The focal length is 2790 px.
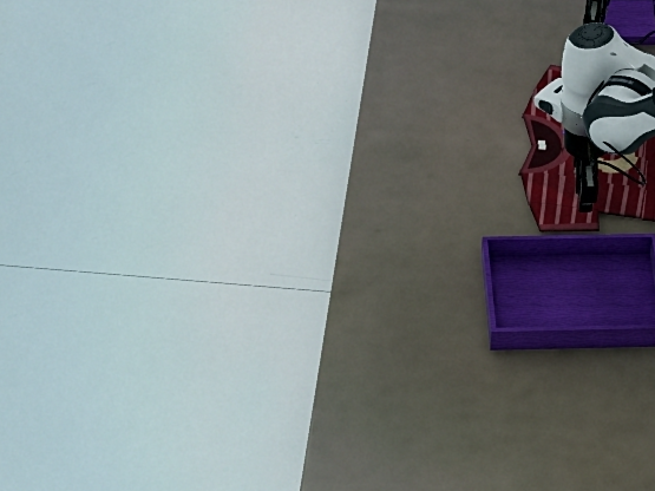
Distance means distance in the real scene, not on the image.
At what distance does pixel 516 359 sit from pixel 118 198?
0.740 metres

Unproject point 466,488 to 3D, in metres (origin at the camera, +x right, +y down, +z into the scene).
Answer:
(0.210, 0.366, 4.208)

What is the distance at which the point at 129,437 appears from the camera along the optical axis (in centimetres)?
428.3

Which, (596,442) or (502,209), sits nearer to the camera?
(596,442)

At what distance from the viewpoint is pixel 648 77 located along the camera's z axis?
168.04 inches

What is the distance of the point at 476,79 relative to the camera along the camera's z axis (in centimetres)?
486.5

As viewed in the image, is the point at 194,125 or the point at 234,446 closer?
the point at 234,446

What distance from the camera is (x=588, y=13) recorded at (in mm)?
4646

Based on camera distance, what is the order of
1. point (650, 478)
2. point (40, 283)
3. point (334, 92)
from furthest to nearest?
point (334, 92) → point (40, 283) → point (650, 478)

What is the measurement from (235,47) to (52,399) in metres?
0.871

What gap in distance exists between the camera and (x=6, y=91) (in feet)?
15.888

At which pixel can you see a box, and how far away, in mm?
(590, 269), 4530 mm

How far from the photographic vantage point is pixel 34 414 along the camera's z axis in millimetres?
4315

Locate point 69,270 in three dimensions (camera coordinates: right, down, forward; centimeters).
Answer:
(-41.8, 4.1, 453.5)

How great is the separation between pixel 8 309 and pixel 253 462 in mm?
508

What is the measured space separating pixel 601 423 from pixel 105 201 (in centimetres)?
93.1

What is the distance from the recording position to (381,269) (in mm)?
4536

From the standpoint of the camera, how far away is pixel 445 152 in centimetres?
473.3
